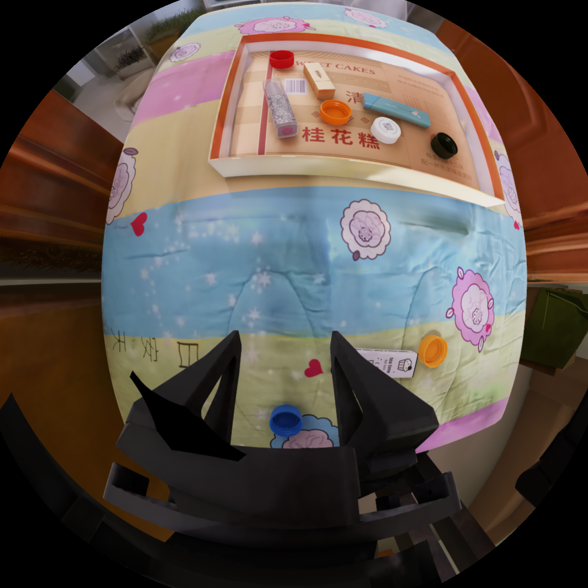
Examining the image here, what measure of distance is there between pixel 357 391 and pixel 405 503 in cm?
47.3

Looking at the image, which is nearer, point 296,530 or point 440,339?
point 296,530

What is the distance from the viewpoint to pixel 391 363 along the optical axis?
17.4 cm

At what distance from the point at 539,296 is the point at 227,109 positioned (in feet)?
2.373

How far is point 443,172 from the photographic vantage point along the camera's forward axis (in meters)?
0.178

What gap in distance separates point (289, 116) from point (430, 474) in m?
0.680

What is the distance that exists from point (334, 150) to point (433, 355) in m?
0.222

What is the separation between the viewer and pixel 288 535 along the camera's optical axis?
0.027 meters

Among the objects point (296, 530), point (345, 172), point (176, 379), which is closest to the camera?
point (296, 530)

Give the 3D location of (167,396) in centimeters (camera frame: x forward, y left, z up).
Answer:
(5.9, 4.2, -3.4)

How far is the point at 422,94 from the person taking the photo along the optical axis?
172mm

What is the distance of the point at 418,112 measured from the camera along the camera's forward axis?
164 millimetres

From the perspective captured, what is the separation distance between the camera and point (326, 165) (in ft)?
0.519

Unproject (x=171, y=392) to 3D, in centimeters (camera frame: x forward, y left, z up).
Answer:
(6.2, 4.2, -3.3)

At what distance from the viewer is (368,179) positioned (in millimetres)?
177

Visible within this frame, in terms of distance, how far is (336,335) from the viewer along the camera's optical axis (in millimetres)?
115

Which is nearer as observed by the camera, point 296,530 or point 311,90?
point 296,530
